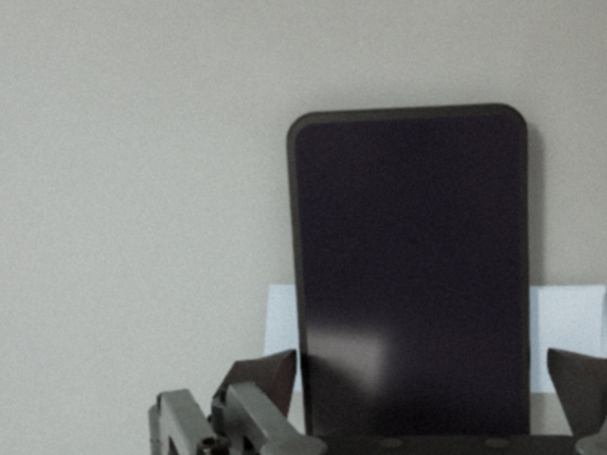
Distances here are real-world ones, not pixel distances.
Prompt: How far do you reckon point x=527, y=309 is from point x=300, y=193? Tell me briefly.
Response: roughly 75 millimeters

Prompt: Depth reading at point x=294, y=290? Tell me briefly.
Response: 234 millimeters, roughly.

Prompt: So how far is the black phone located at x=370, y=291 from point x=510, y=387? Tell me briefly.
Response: My estimate is 51 millimeters.

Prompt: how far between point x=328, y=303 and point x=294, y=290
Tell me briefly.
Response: My estimate is 16 millimeters.

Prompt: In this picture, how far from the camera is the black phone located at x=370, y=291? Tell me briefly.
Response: Somewhere near 220 millimeters.

